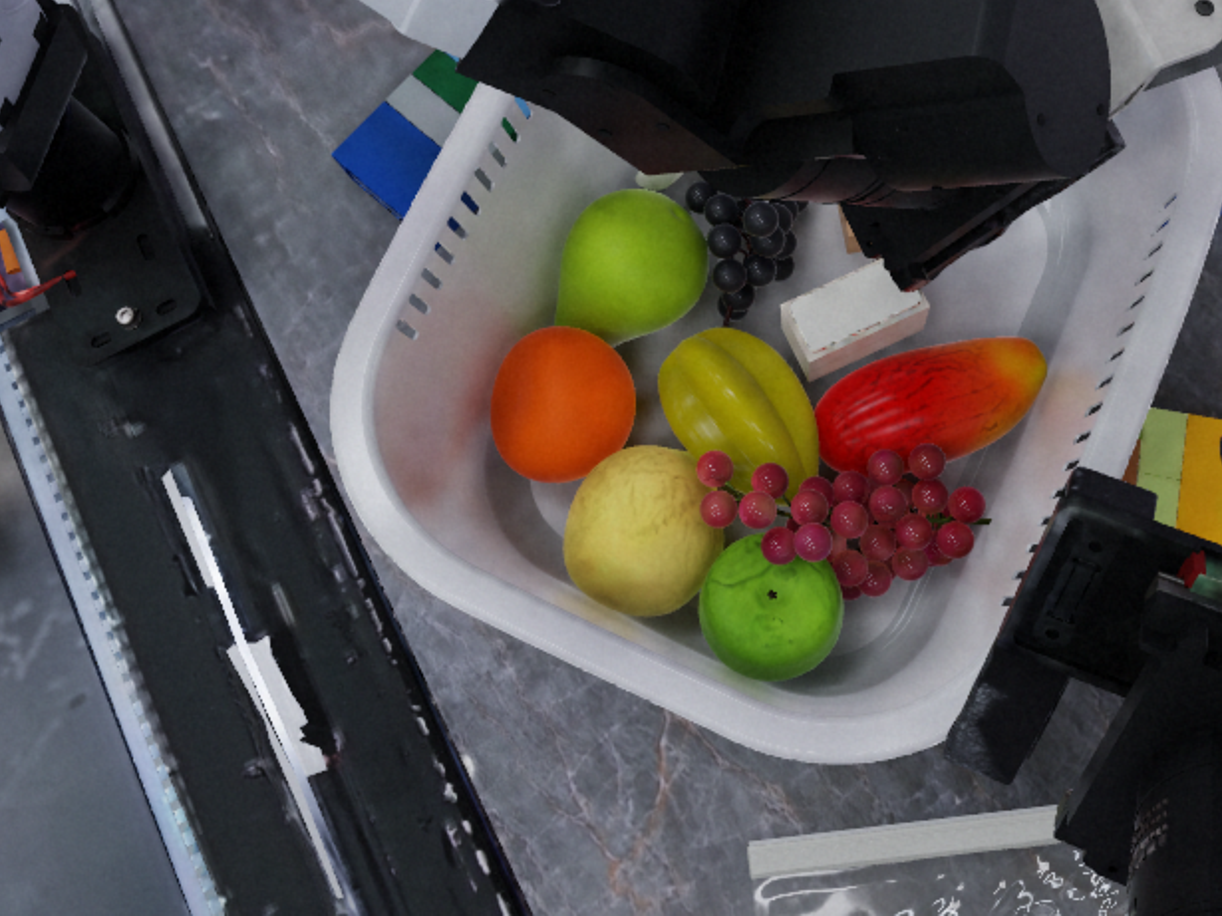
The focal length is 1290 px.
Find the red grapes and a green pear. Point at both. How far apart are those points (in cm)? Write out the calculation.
Red grapes: pixel (803, 535), depth ≈ 54.5 cm
Green pear: pixel (607, 295), depth ≈ 59.3 cm
Difference across the image ≈ 13.6 cm
Depth difference = 59.3 − 54.5 = 4.8 cm
Straight-line distance = √(difference across the image² + depth difference²) = √(13.6² + 4.8²) = 14.4 cm
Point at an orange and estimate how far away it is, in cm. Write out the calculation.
Position in the image: (551, 382)
Opposite edges: (563, 326), (563, 482)
Size in the image = 482 − 326 = 156 px
True size ≈ 7.1 cm
Distance = focal length × true size ÷ size in the image = 1290 × 7.1 ÷ 156 = 58.7 cm
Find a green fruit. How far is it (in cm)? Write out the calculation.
Position in the image: (789, 616)
Opposite edges: (703, 583), (837, 639)
Size in the image = √((837 − 703)² + (639 − 583)²) = 145 px
True size ≈ 6.4 cm
Distance = focal length × true size ÷ size in the image = 1290 × 6.4 ÷ 145 = 56.9 cm
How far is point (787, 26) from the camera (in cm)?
35.7
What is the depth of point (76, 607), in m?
0.647
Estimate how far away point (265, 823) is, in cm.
59.7
